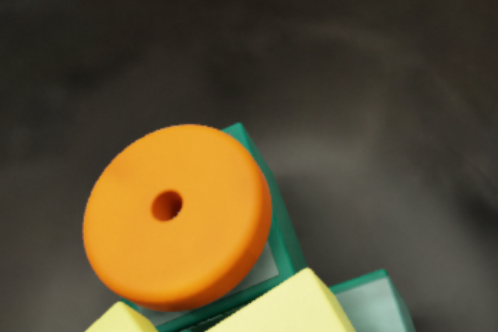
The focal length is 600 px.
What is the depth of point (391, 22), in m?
0.135
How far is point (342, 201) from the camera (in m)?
0.151
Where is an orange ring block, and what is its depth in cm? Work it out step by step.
Position in the image: (119, 240)
Opposite edges: (109, 288), (247, 150)
Size in the image = √((247 − 109)² + (288 − 150)²) = 195 px
True size ≈ 3.8 cm
Depth = focal length × true size / size in the image = 600 × 3.8 / 195 = 11.7 cm
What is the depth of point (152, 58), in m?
0.155
